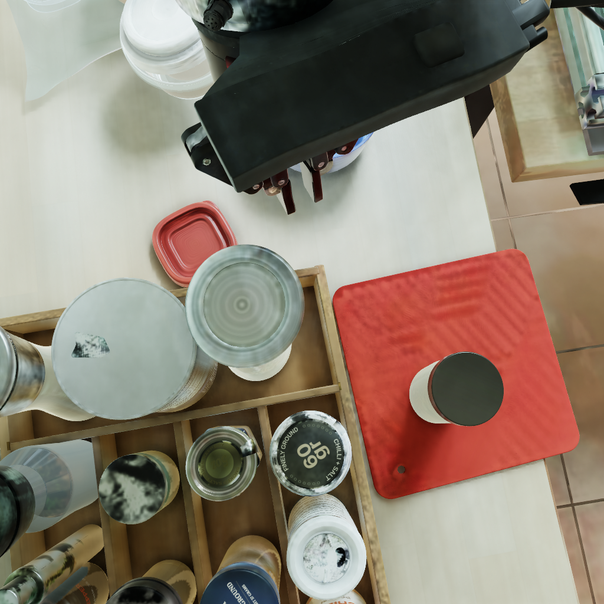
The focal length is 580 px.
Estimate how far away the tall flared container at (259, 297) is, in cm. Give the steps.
True span ≈ 6.5 cm
Edges: (222, 363), (267, 248)
Apparent span = sqrt((267 - 222)^2 + (363 - 248)^2) = 123 px
Depth = focal length * true span / apparent span = 580 * 6.5 / 123 = 30.7 cm
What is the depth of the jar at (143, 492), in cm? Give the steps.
True span ≈ 4.6 cm
Edges: (118, 458), (158, 511)
Apparent span = sqrt((158 - 118)^2 + (511 - 458)^2) = 66 px
Depth = focal length * true span / apparent span = 580 * 4.6 / 66 = 40.4 cm
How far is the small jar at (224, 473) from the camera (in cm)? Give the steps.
True span ≈ 4.9 cm
Edges: (224, 425), (224, 500)
Apparent span = 500 - 425 = 75 px
Depth = focal length * true span / apparent span = 580 * 4.9 / 75 = 37.9 cm
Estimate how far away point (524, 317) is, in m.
0.505
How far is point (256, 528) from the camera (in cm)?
46.0
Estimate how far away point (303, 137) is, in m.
0.235
